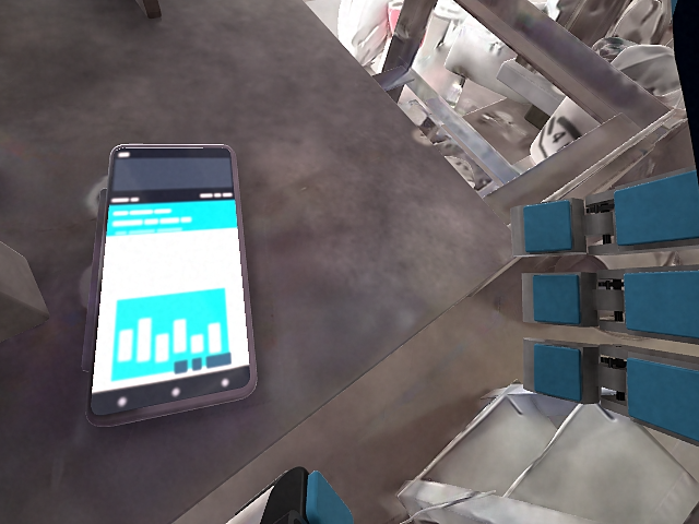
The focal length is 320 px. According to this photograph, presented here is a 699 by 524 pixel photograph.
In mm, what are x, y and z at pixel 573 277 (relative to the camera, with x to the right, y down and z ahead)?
(99, 7, 144)

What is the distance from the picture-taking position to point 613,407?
0.445 feet

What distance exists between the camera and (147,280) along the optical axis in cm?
17.5

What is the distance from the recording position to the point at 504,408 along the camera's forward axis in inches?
33.29

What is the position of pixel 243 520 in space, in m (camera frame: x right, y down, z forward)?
(-0.201, 0.485, 0.610)

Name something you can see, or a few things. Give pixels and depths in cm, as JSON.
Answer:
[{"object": "black smartphone", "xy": [180, 260], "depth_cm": 18.4}]

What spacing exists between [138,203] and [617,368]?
25.8 centimetres

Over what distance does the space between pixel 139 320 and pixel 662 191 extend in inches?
9.04

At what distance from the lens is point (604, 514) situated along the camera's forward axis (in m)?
0.510

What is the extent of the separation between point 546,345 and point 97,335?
21.5cm

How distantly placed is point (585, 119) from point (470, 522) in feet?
2.425

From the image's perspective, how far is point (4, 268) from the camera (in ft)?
0.534

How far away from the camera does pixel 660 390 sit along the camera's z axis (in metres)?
0.115

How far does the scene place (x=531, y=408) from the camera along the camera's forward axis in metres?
0.853

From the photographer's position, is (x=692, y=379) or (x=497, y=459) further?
(x=497, y=459)

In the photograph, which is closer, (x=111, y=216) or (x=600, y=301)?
(x=600, y=301)

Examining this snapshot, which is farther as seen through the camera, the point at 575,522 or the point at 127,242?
the point at 575,522

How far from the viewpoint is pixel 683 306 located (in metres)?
0.109
